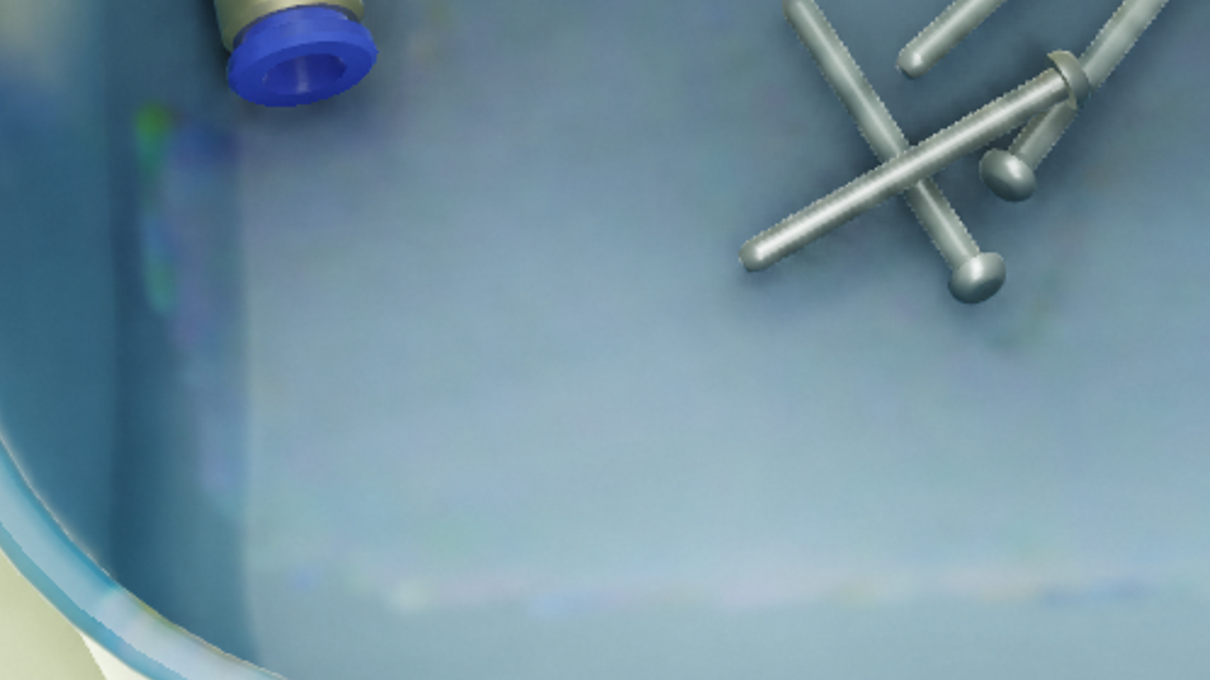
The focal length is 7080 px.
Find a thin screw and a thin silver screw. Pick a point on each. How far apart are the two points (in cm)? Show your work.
Thin screw: at (1140, 15), depth: about 59.9 cm
Thin silver screw: at (1075, 93), depth: about 58.9 cm
Offset across the image: about 0.9 cm
Depth offset = 59.9 - 58.9 = 1.0 cm
Straight-line distance = sqrt(offset across the image^2 + depth offset^2) = sqrt(0.9^2 + 1.0^2) = 1.3 cm
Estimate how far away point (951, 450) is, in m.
0.581
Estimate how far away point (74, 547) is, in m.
0.503
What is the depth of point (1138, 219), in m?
0.592
